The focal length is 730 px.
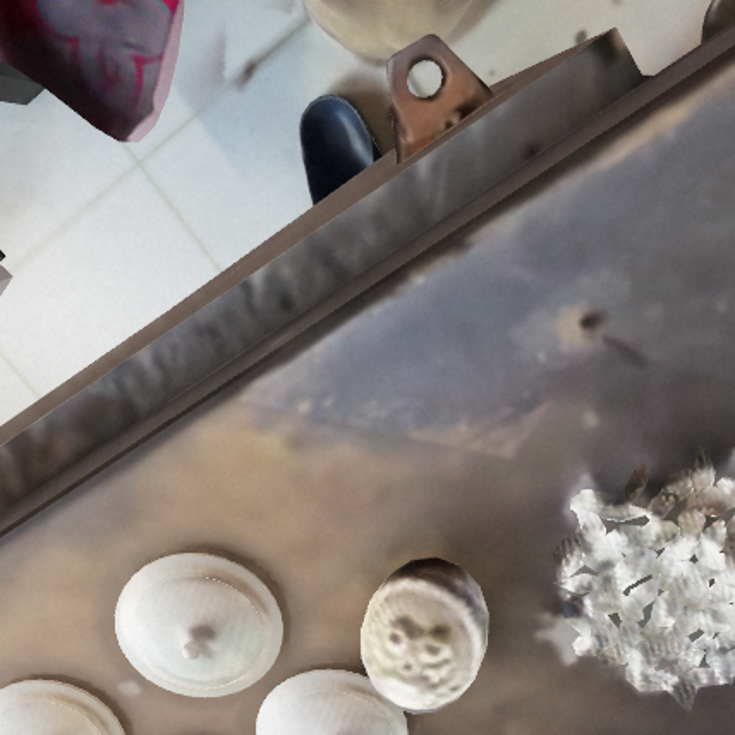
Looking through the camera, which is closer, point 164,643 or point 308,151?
point 164,643

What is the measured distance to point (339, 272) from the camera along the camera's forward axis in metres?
0.126

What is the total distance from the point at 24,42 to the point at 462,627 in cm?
42.1

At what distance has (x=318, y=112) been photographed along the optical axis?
0.830 metres

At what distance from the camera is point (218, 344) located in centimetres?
12.8

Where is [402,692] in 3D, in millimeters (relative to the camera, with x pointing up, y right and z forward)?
(-51, 5, 113)

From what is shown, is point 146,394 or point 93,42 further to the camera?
point 93,42

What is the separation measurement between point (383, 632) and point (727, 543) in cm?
5.4

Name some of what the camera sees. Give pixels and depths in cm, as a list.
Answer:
- round lid (182,605): 11.5 cm

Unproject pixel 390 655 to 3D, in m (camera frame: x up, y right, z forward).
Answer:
(-0.045, 0.003, 0.110)

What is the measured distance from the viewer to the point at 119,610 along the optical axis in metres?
0.118

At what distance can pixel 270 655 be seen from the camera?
121 millimetres

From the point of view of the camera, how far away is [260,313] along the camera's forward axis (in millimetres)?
127

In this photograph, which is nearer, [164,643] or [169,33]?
[164,643]

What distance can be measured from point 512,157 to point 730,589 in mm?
75

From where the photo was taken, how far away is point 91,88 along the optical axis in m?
0.416

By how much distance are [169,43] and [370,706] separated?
1.302ft

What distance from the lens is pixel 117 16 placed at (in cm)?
40.1
